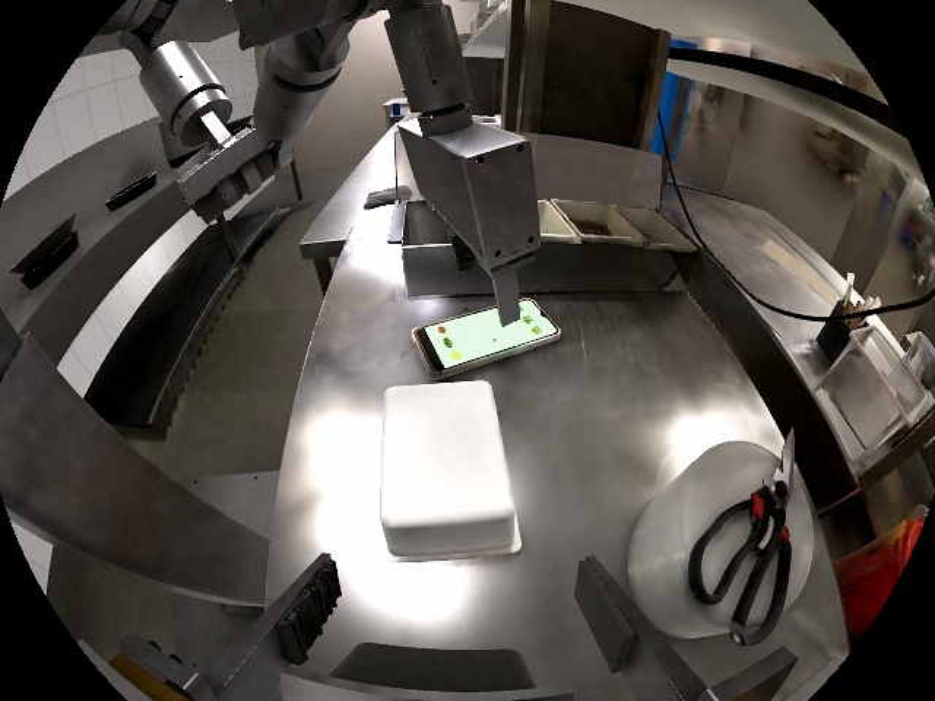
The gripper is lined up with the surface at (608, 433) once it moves 143 mm right and 23 mm up.
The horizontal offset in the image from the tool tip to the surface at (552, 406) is 90 mm right.
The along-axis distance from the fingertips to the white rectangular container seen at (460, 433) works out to 116 mm.
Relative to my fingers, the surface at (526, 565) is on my right.
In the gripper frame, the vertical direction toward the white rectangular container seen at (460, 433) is up.
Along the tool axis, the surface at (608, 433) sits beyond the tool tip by 196 mm.
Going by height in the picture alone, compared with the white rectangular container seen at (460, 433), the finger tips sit lower.
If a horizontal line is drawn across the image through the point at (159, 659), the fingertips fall above it.
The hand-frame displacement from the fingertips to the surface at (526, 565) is 50 mm right, 68 mm down and 117 mm forward.
